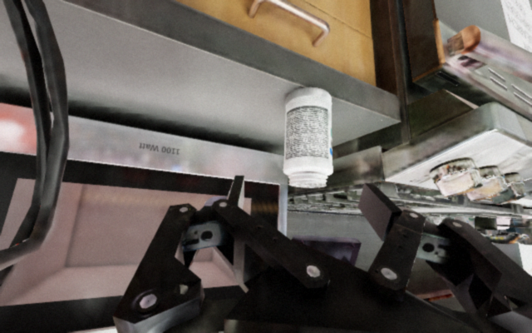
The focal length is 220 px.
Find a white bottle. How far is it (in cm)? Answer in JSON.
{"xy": [305, 127], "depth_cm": 22.5}
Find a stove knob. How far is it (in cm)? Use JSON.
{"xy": [454, 176], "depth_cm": 27.8}
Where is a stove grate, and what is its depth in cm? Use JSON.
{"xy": [328, 201], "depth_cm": 44.1}
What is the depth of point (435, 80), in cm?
30.9
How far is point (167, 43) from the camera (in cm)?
18.6
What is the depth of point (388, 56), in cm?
35.6
